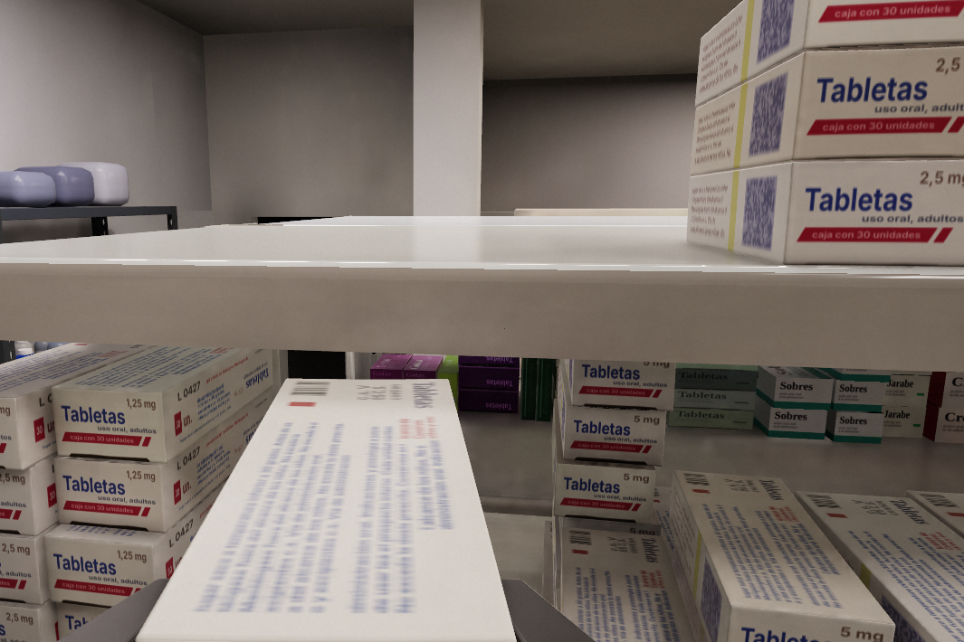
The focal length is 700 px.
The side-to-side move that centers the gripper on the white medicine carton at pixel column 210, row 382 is 6.5 cm left.
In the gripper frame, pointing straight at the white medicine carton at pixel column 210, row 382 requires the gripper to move down.
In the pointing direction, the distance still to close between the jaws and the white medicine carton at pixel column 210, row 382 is 17.9 cm.
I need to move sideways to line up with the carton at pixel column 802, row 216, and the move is 11.1 cm right.
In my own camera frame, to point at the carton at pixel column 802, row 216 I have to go up.
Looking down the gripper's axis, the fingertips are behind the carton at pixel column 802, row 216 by 9.0 cm.
